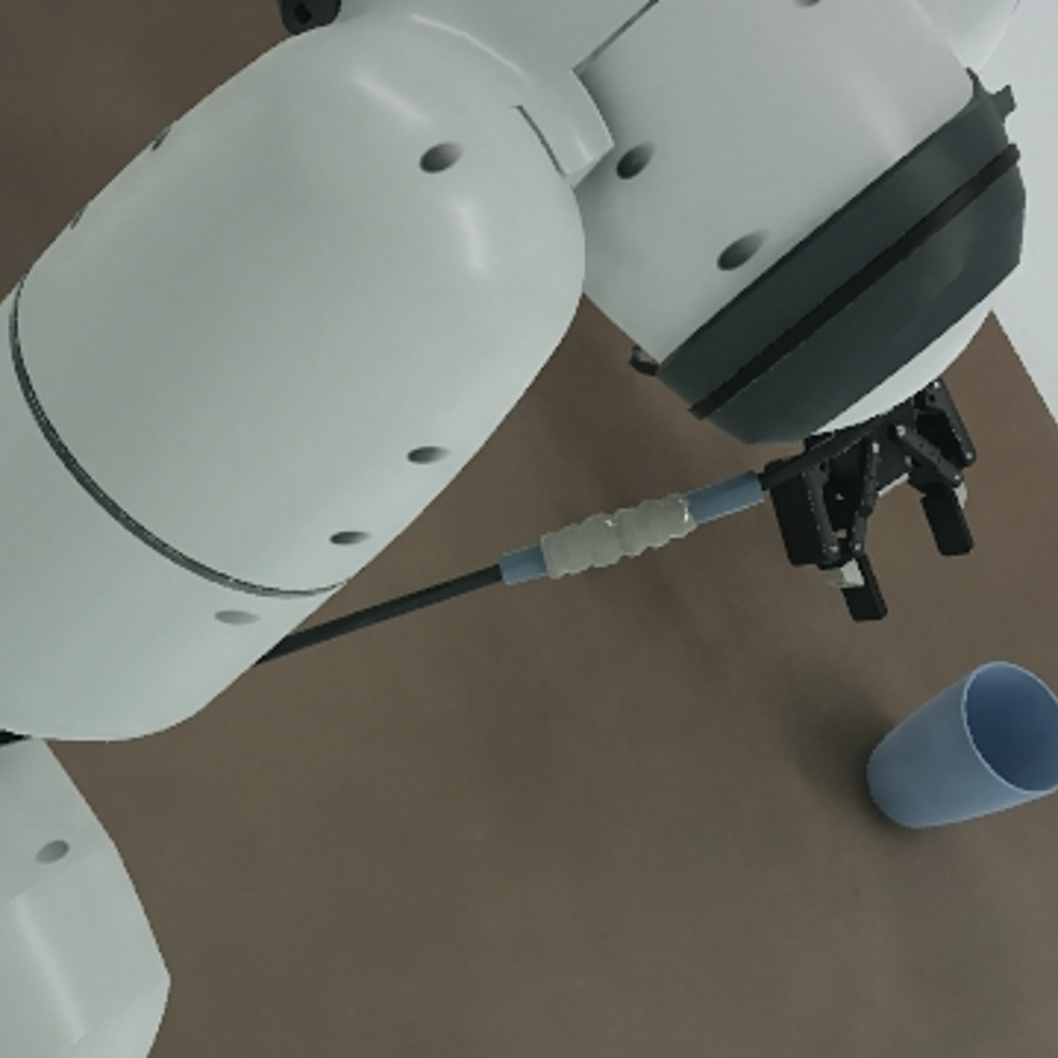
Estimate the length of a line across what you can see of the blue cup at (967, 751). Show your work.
Physical span ≈ 7.3 cm
Edge pixels: (946, 687), (988, 813)
Span in the image = √((988 - 946)² + (813 - 687)²) = 133 px
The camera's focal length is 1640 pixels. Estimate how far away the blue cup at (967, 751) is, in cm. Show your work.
Depth = focal length × physical span / span in the image = 1640 × 7.3 / 133 = 90.0 cm
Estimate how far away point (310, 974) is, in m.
0.789
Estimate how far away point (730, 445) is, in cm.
106.7
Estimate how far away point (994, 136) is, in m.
0.400
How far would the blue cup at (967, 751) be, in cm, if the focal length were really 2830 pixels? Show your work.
Depth = focal length × physical span / span in the image = 2830 × 7.3 / 133 = 155.3 cm
